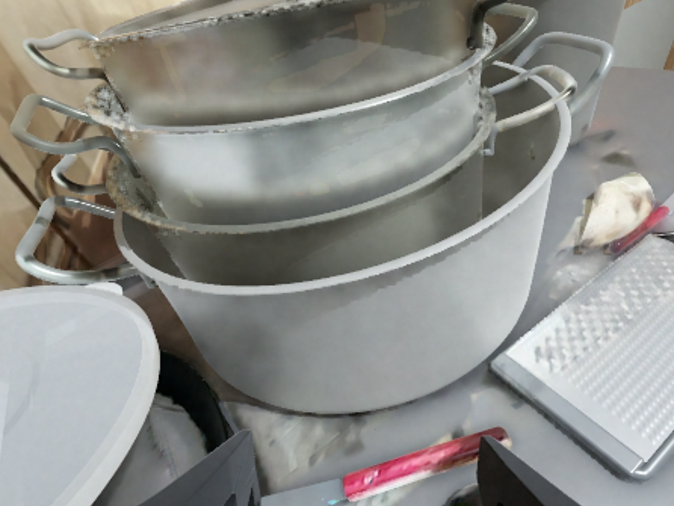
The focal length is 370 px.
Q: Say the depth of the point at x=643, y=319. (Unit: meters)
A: 0.292m.
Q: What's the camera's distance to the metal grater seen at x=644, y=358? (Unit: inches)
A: 10.5in.
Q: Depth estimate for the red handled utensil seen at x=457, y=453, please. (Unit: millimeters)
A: 238mm.
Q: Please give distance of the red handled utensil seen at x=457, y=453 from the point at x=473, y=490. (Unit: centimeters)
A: 2.2cm.
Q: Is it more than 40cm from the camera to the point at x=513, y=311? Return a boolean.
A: False
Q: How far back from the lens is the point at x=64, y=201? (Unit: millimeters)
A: 344mm.
